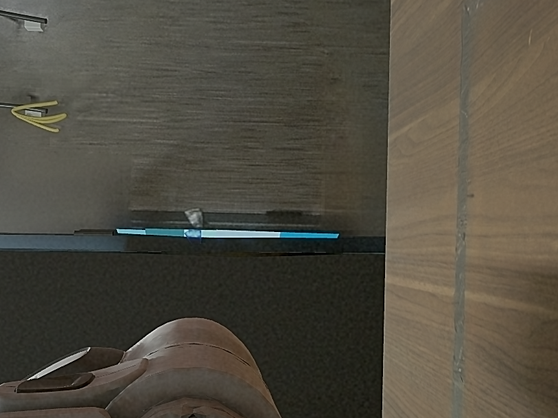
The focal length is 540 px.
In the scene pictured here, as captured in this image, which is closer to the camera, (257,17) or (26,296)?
(26,296)

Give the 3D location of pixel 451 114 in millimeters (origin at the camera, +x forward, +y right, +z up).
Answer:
(510, 154, 84)

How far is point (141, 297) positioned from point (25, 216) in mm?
456

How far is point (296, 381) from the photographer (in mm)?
1692

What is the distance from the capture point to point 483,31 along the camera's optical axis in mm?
456

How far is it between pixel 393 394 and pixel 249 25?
1.501 m

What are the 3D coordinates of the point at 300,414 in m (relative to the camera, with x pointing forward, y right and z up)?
(1.704, 0.069, -0.660)

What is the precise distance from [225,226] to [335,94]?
578 mm

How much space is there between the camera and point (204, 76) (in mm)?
1827

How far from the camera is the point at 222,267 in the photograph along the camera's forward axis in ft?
5.628

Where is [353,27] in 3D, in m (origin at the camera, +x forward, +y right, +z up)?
(1.915, 0.246, 0.607)

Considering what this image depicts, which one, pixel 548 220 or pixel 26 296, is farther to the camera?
pixel 26 296

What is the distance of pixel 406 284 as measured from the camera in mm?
608

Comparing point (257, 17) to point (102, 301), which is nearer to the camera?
point (102, 301)

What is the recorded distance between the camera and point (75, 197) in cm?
172.6

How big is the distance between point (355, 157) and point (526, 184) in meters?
1.501

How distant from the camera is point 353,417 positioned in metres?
1.729

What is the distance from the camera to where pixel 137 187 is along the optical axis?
1758mm

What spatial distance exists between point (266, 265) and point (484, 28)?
133.8cm

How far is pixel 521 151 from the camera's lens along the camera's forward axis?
0.389 m

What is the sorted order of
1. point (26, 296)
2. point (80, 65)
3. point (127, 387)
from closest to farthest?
1. point (127, 387)
2. point (26, 296)
3. point (80, 65)

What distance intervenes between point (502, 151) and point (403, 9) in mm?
311

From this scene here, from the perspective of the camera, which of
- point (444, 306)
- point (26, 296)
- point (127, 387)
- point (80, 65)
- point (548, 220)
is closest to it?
point (127, 387)
